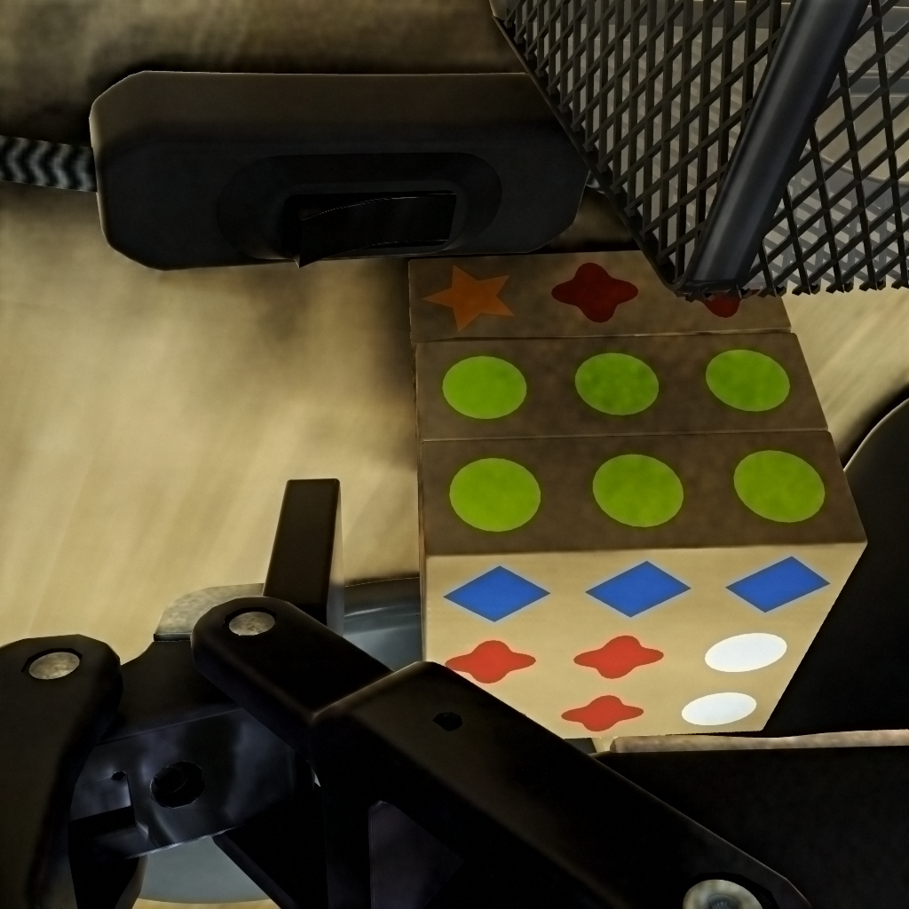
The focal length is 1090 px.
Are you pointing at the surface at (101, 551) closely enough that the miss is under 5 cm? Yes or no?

no

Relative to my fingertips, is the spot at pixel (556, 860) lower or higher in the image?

lower

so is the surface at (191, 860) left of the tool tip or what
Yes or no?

yes

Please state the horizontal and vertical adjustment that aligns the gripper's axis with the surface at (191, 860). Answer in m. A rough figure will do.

left 0.09 m, then down 0.14 m

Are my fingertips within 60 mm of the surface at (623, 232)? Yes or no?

yes

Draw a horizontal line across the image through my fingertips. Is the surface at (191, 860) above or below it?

below

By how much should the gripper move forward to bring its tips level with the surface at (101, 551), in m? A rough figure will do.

0.03 m

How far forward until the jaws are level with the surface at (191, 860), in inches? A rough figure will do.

3 in

